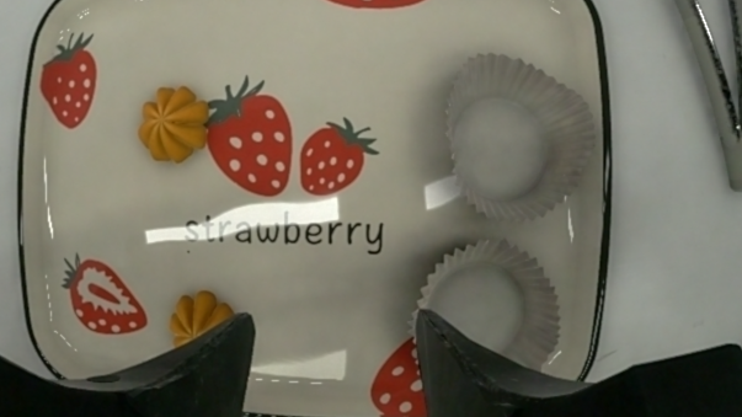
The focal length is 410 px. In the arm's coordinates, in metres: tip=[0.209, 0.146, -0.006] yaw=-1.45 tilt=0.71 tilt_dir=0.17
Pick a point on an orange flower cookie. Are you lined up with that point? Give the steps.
Orange flower cookie: pixel (166, 133)
Spot straight below the gripper: (342, 271)
Gap right in the picture ≈ -0.091 m
Gap up in the picture ≈ 0.073 m
Picture right, in the arm's axes = (cos(yaw), sin(yaw)) = (cos(-1.45), sin(-1.45)) = (0.121, -0.993)
Picture up, in the arm's axes = (-sin(yaw), cos(yaw)) = (0.993, 0.121)
Move = gap right × picture right + gap up × picture up = -0.091 × (0.121, -0.993) + 0.073 × (0.993, 0.121) = (0.061, 0.099) m
Goal = tip + move = (0.209, 0.146) + (0.061, 0.099) = (0.270, 0.245) m
Length of the move = √(0.061² + 0.099²) = 0.116 m
Lined up (within 0.02 m)? 0.116 ≥ 0.02, so no
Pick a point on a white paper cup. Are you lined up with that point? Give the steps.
White paper cup: pixel (535, 108)
Spot straight below the gripper: (342, 271)
Gap right in the picture ≈ 0.104 m
Gap up in the picture ≈ 0.086 m
Picture right, in the arm's axes = (cos(yaw), sin(yaw)) = (cos(-1.45), sin(-1.45)) = (0.121, -0.993)
Picture up, in the arm's axes = (-sin(yaw), cos(yaw)) = (0.993, 0.121)
Move = gap right × picture right + gap up × picture up = 0.104 × (0.121, -0.993) + 0.086 × (0.993, 0.121) = (0.098, -0.093) m
Goal = tip + move = (0.209, 0.146) + (0.098, -0.093) = (0.307, 0.053) m
Length of the move = √(0.098² + (-0.093)²) = 0.135 m
Lined up (within 0.02 m)? 0.135 ≥ 0.02, so no
